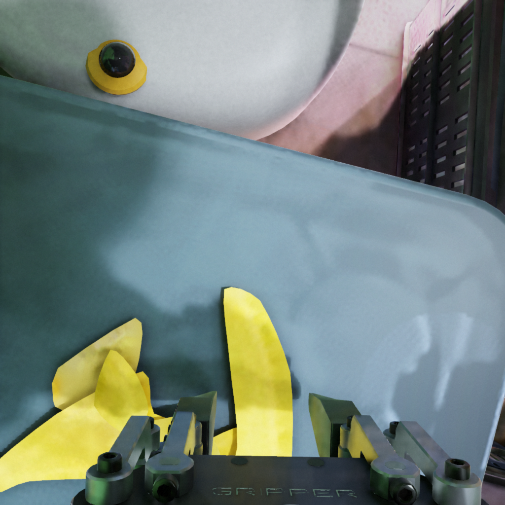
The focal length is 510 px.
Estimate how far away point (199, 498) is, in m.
0.112
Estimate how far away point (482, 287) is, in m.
0.240
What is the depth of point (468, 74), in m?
0.641
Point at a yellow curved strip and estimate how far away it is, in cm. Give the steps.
Position in the image: (261, 351)
Edges: (231, 374), (289, 369)
Span in pixels = √((289 - 231)² + (374 - 369)²) = 58 px
True span ≈ 2.6 cm
Distance = focal length · true span / span in pixels = 510 · 2.6 / 58 = 22.9 cm
